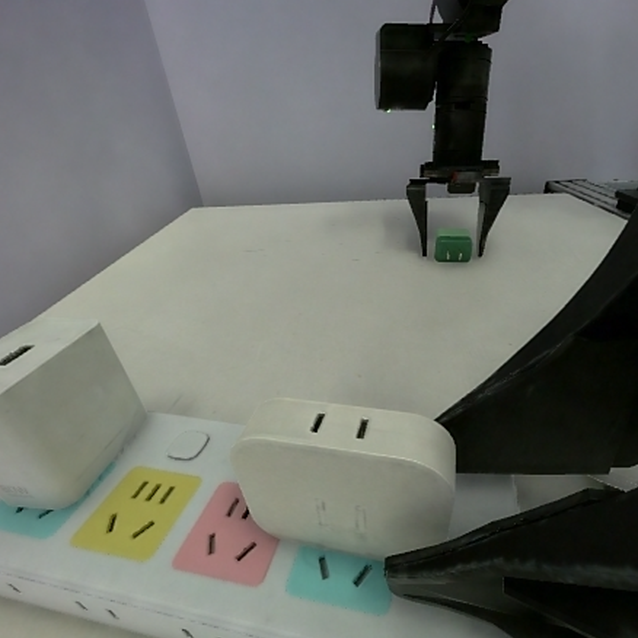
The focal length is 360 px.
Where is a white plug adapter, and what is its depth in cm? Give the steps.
Pixel: (391, 477)
Edge pixels: (231, 466), (454, 494)
Apparent span = √((454 − 231)² + (494 − 466)²) = 225 px
Physical span ≈ 6.4 cm
Depth = focal length × physical span / apparent span = 360 × 6.4 / 225 = 10.2 cm
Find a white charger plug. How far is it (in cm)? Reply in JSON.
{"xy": [31, 383], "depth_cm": 12.3}
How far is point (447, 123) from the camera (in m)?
0.390
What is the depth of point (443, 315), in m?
0.318
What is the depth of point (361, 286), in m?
0.371
